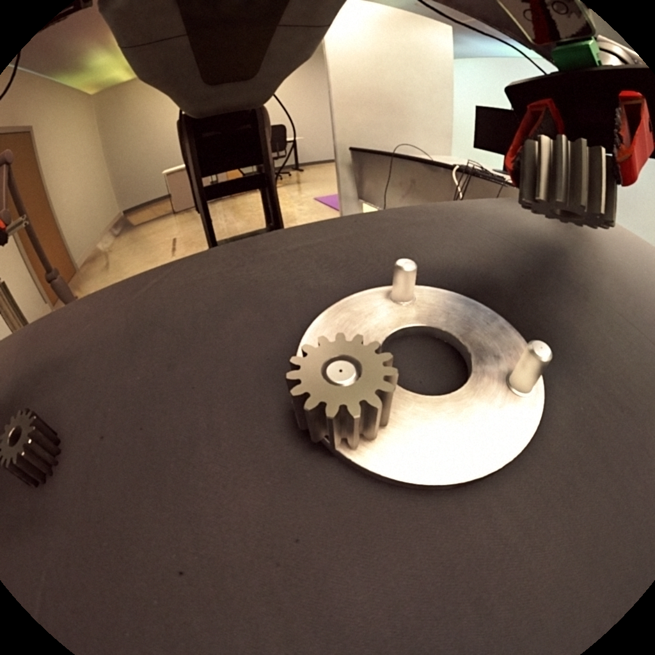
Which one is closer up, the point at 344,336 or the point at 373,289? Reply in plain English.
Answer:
Comparing the point at 344,336 with the point at 373,289, the nearer to the camera is the point at 344,336.
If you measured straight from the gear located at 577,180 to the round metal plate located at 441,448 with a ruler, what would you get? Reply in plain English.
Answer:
The gear located at 577,180 and the round metal plate located at 441,448 are 11.3 centimeters apart.
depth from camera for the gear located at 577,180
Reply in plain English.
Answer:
The gear located at 577,180 appears at a camera distance of 5.9 centimeters.
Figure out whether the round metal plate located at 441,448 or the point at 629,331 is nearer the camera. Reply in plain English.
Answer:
In the comparison between the point at 629,331 and the round metal plate located at 441,448, the closer to the camera is the round metal plate located at 441,448.
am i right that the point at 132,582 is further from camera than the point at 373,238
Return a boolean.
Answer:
False
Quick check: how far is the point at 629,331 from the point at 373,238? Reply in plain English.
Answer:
Straight-line distance, the point at 629,331 to the point at 373,238: 26.9 centimeters.
